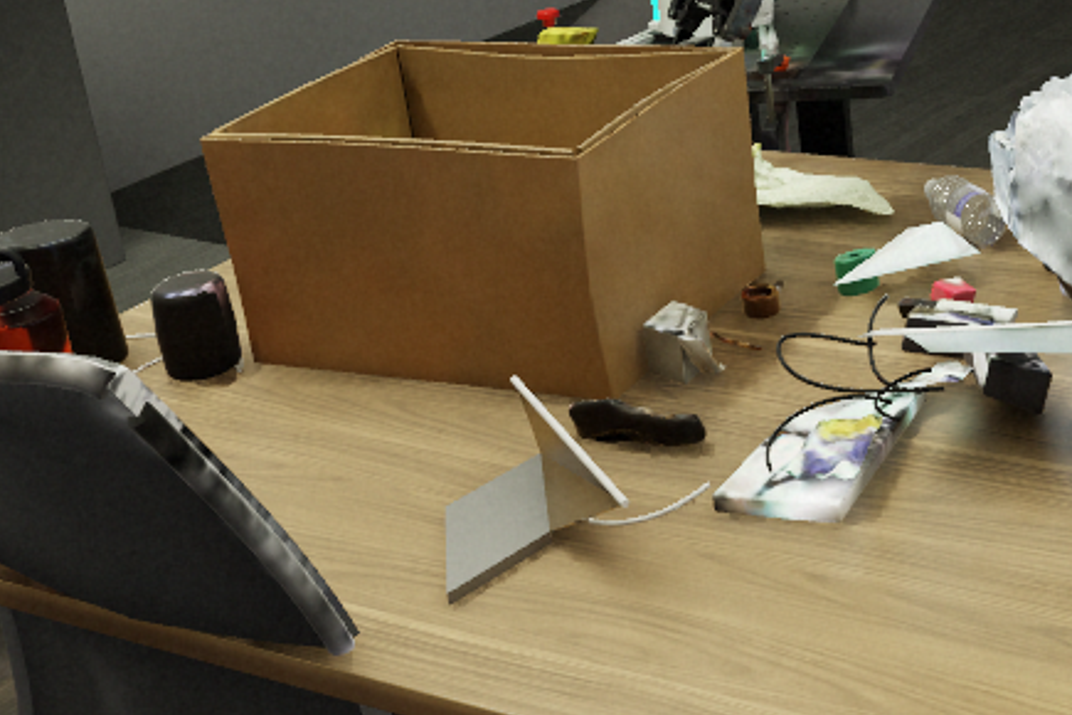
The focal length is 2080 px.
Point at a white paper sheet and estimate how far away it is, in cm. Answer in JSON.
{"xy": [1065, 339], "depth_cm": 190.7}
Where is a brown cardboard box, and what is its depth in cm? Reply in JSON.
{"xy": [568, 257], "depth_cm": 204.1}
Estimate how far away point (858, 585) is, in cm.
171.0
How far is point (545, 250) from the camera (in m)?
2.049
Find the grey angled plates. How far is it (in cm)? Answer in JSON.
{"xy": [518, 499], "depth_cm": 189.2}
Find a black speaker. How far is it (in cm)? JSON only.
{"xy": [205, 339], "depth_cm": 223.8}
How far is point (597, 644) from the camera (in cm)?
166.7
